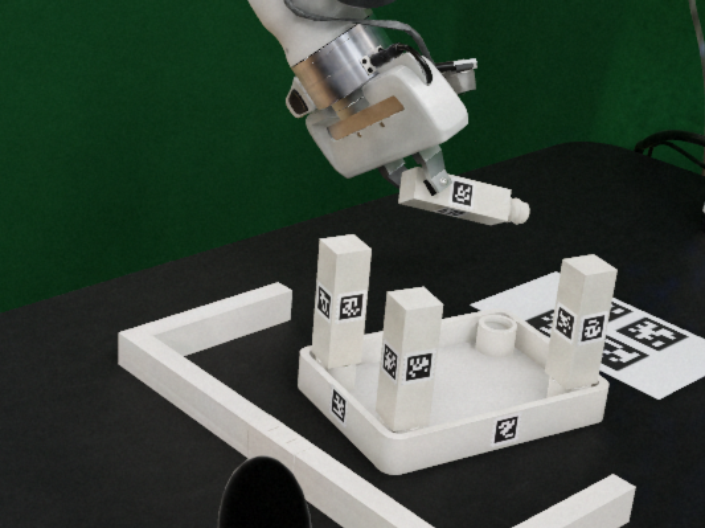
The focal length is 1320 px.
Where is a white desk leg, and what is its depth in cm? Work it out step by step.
Position in the image: (419, 306)
Edges: (402, 429), (416, 287)
Span in pixels = √((416 - 402)² + (429 - 287)²) = 143 px
True span ≈ 10.6 cm
Depth = focal length × true span / span in pixels = 1320 × 10.6 / 143 = 97.8 cm
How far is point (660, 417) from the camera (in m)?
1.07
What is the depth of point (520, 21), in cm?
215.3
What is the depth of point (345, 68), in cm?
114.6
